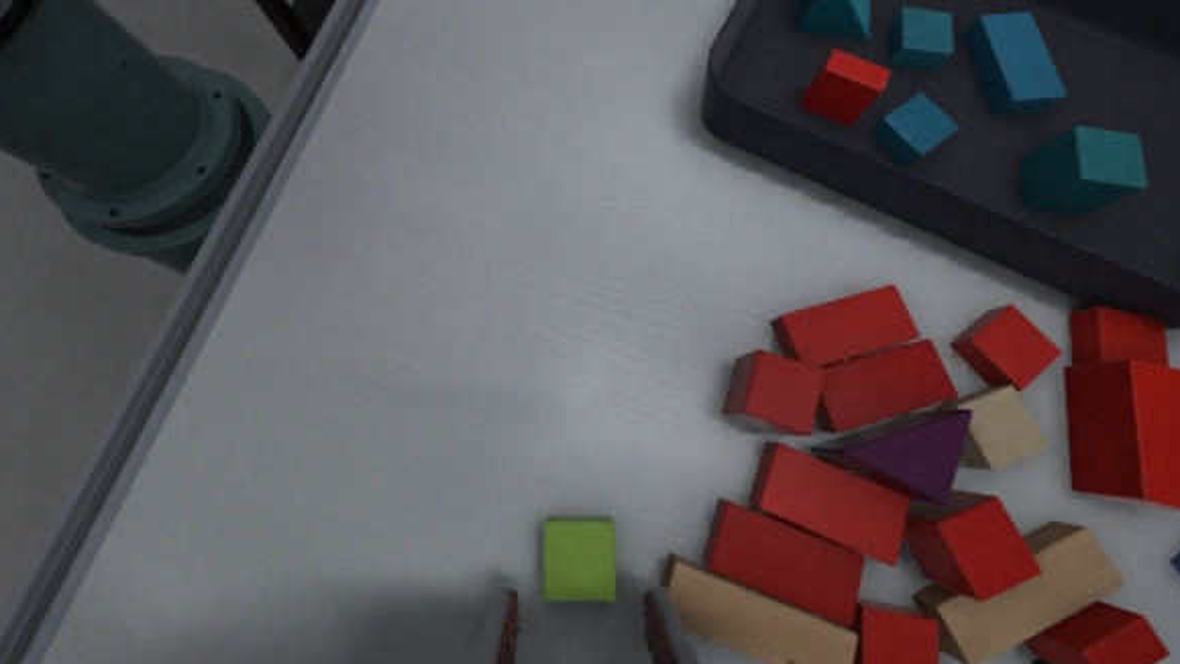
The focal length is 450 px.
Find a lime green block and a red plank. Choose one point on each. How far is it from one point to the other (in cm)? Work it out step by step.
Lime green block: pixel (567, 540), depth ≈ 19.0 cm
Red plank: pixel (797, 479), depth ≈ 19.6 cm
Offset across the image ≈ 10.2 cm
Depth offset = 19.6 − 19.0 = 0.6 cm
Straight-line distance = √(offset across the image² + depth offset²) = √(10.2² + 0.6²) = 10.2 cm
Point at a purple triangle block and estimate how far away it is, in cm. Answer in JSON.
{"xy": [903, 445], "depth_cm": 18.5}
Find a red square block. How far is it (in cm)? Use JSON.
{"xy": [991, 343], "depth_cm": 21.1}
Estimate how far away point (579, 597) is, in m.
0.185
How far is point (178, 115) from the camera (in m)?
0.297
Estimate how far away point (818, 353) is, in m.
0.211
